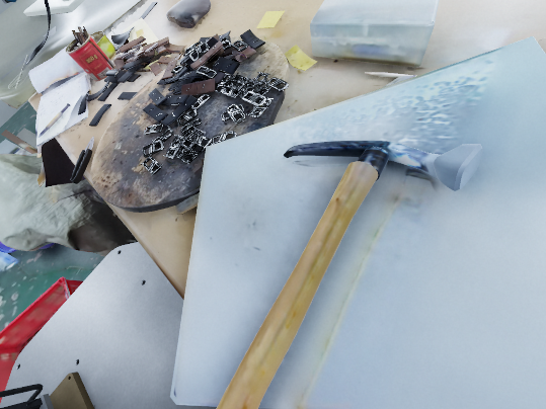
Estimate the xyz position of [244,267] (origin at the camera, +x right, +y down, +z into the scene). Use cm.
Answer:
(-3.0, 5.8, 20.3)

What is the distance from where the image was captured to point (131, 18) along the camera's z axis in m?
0.637

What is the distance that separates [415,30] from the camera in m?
0.273

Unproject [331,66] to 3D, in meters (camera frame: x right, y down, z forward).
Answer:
(0.078, -0.201, 0.343)

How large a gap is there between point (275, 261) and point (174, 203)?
0.164 meters

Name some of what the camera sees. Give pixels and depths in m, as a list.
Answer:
- white paper (56, 90): 0.508 m
- pale rectangular block (364, 23): 0.292 m

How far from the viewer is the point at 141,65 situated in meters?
0.466

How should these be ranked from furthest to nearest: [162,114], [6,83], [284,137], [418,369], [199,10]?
[6,83] > [199,10] > [162,114] > [284,137] > [418,369]

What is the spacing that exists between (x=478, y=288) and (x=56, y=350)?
0.834 meters

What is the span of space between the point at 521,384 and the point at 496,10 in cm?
41.7

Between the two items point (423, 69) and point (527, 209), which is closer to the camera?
point (527, 209)

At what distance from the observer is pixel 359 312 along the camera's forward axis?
16.3cm

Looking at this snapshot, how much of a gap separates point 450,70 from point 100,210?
105.7 centimetres

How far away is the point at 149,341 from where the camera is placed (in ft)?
1.594

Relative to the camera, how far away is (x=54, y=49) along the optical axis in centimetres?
59.3

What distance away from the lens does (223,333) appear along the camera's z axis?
0.184 metres

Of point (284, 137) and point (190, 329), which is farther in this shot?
point (284, 137)

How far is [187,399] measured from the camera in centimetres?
17.1
